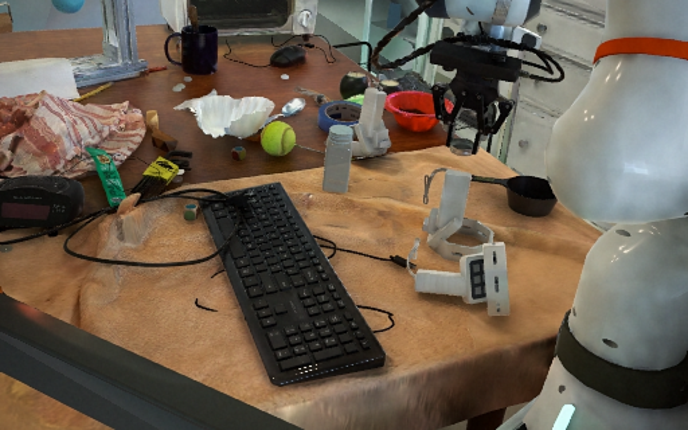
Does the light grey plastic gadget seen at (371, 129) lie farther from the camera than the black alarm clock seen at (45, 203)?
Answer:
Yes.
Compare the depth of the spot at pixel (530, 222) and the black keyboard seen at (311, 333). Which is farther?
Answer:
The spot at pixel (530, 222).
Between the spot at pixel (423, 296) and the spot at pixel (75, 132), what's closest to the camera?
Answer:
The spot at pixel (423, 296).
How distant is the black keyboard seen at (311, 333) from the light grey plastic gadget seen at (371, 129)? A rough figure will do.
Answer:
~2ft.
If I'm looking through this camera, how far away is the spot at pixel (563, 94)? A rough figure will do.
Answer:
~9ft.
